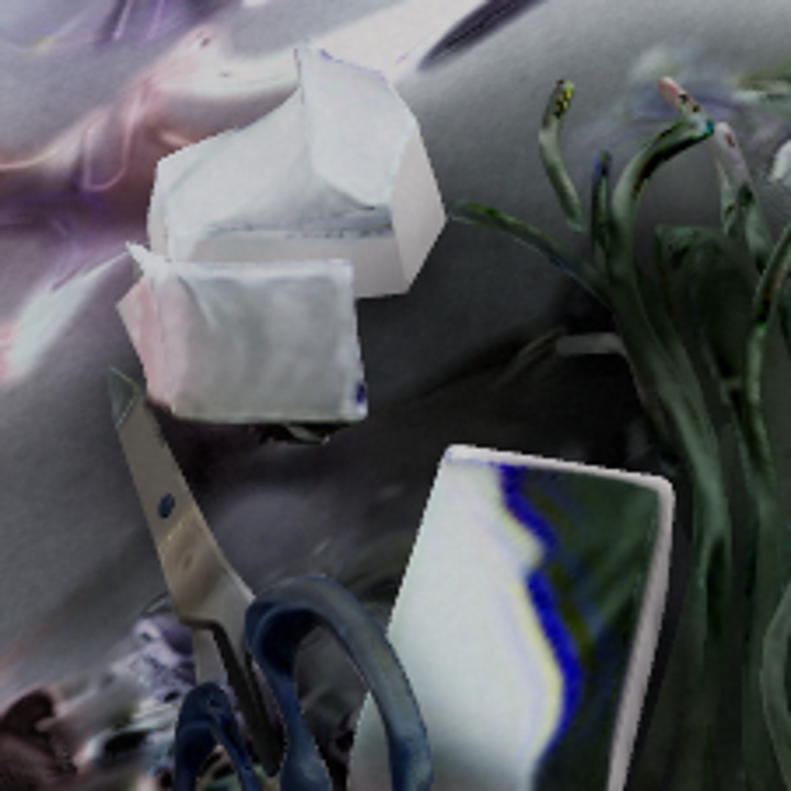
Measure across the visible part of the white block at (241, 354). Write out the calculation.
Actual size ≈ 3.7 cm
Opposite edges: (236, 422), (249, 263)
Size in pixels = √((249 - 236)² + (422 - 263)²) = 160 px
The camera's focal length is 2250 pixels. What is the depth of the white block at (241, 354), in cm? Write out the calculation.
Distance from the camera = focal length × actual size / size in pixels = 2250 × 3.7 / 160 = 52.0 cm
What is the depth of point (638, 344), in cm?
52.3
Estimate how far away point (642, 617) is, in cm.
46.1
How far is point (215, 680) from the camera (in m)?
0.497
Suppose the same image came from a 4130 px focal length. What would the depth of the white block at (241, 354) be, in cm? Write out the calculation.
Distance from the camera = focal length × actual size / size in pixels = 4130 × 3.7 / 160 = 95.5 cm
